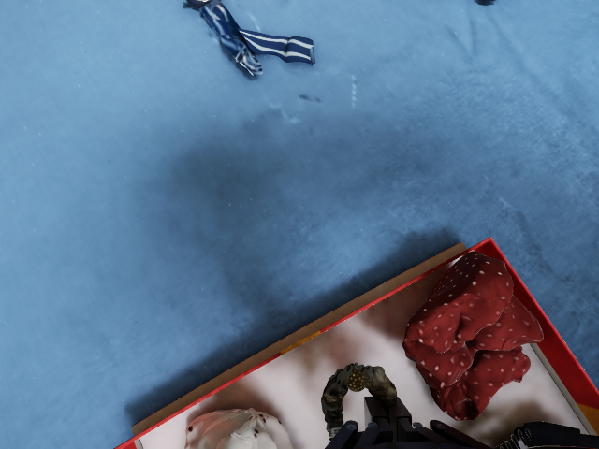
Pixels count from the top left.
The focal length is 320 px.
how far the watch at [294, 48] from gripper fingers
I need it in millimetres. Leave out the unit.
286

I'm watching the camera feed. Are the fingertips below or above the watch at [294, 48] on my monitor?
below

